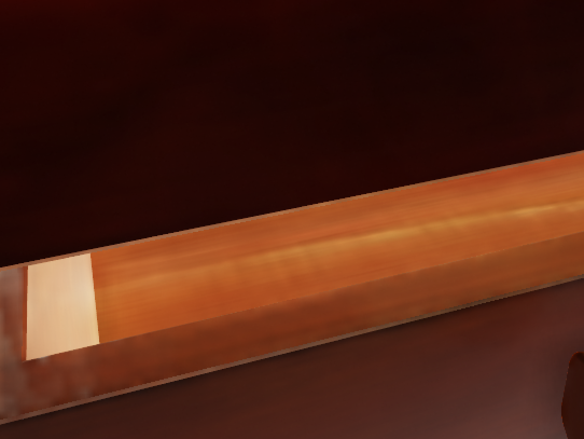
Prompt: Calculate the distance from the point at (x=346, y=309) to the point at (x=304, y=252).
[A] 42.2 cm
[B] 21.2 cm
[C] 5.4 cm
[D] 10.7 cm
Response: [D]

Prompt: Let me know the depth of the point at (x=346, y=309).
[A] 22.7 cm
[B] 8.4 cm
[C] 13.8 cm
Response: [B]

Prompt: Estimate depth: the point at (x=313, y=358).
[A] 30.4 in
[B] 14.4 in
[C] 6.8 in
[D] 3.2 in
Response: [D]

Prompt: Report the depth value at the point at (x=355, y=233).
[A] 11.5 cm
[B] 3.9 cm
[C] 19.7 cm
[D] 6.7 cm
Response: [C]

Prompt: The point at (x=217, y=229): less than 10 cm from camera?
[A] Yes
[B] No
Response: [B]

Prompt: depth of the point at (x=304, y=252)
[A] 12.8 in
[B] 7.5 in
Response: [B]

